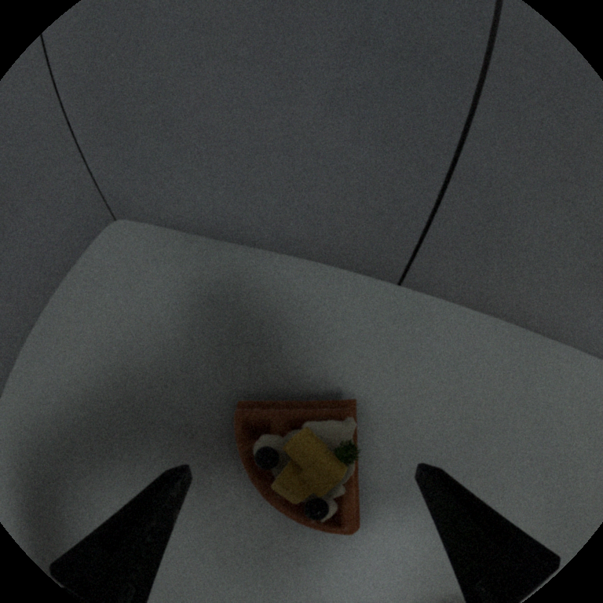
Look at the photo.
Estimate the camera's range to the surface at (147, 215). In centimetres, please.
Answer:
Roughly 27.7 centimetres.
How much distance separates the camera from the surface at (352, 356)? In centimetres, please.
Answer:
Roughly 19.9 centimetres.
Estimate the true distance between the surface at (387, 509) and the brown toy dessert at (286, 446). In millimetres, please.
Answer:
Roughly 103 millimetres.
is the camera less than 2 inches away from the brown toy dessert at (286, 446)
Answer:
No.
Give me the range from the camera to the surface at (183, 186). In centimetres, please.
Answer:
Roughly 21.6 centimetres.
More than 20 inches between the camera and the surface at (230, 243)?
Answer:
No.
